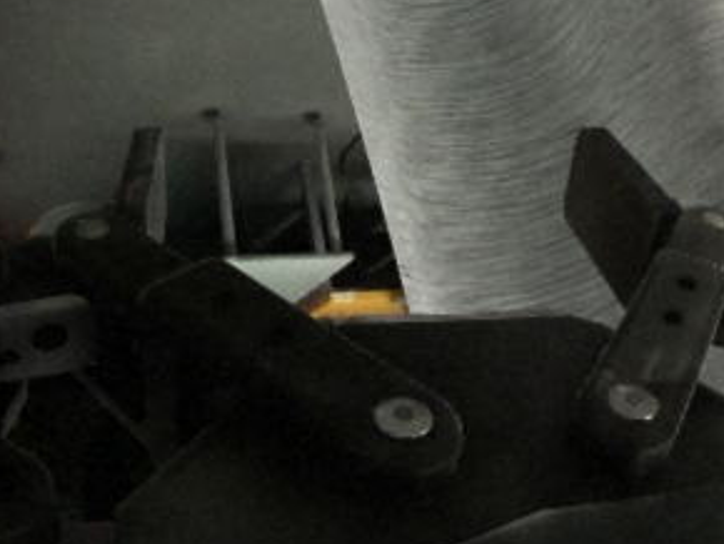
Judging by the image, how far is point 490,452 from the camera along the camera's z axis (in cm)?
8.6

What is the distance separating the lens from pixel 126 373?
12.1 centimetres

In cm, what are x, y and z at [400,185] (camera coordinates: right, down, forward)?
(1.3, -2.8, 26.2)

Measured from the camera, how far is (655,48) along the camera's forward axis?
25.2 cm

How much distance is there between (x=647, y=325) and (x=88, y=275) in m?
0.073

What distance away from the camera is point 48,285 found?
10.9 cm

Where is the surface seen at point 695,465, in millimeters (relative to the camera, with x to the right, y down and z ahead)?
(38, 22, 85)

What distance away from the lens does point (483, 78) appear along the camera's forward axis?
1.045 ft

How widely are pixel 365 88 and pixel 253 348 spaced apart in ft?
0.598

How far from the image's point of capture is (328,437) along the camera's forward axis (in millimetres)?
80

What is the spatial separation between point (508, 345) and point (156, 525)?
4.9 centimetres

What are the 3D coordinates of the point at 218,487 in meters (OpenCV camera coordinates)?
(-0.014, 0.022, 0.079)

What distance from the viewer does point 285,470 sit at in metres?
0.082

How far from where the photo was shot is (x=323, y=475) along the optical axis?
0.082 m

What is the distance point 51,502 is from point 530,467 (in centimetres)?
4.9

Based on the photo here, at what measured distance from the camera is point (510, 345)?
10.2 centimetres

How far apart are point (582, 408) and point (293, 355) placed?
3.2cm
